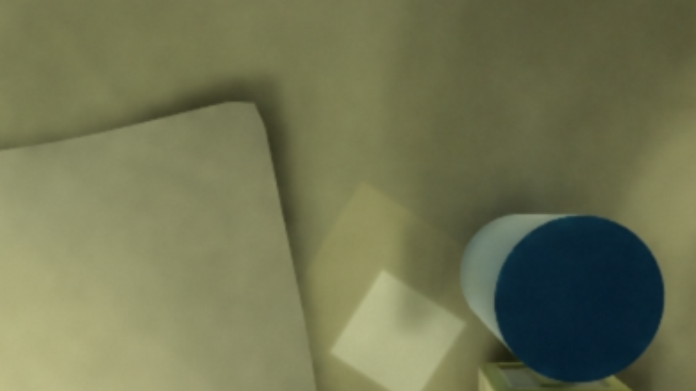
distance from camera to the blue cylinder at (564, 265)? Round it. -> 13 cm
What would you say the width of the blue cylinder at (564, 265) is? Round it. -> 3 cm
